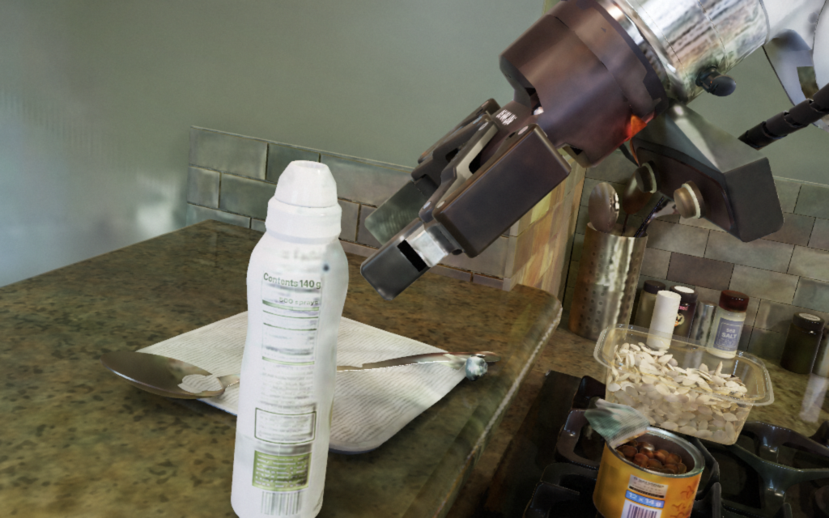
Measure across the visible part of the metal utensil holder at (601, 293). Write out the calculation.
Real size: about 20.3 cm
Edge pixels: (595, 341), (618, 223)
Size in the image = sqrt((618 - 595)^2 + (341 - 223)^2) = 120 px
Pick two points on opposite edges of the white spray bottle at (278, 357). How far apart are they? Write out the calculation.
Real size: about 5.0 cm
Edge pixels: (242, 355), (336, 362)
Size in the image = sqrt((336 - 242)^2 + (362 - 355)^2) = 94 px
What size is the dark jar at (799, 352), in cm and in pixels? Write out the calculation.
Real size: about 7.2 cm
Edge pixels: (794, 372), (806, 329)
Size in the image = sqrt((806 - 794)^2 + (372 - 329)^2) = 45 px
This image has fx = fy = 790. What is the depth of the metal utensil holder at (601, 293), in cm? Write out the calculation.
Distance from the camera = focal length * real size / size in the image = 790 * 20.3 / 120 = 133.6 cm
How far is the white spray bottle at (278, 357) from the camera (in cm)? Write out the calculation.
Distance from the camera = focal length * real size / size in the image = 790 * 5.0 / 94 = 42.0 cm
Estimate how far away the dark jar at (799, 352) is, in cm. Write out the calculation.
Distance from the camera = focal length * real size / size in the image = 790 * 7.2 / 45 = 126.4 cm
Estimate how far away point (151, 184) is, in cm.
104.3
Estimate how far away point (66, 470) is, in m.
0.467
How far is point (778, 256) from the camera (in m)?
1.262
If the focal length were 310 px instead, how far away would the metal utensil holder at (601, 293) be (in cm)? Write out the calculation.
Distance from the camera = focal length * real size / size in the image = 310 * 20.3 / 120 = 52.4 cm
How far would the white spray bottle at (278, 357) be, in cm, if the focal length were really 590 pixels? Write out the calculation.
Distance from the camera = focal length * real size / size in the image = 590 * 5.0 / 94 = 31.4 cm
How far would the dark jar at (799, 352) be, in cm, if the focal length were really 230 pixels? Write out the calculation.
Distance from the camera = focal length * real size / size in the image = 230 * 7.2 / 45 = 36.8 cm
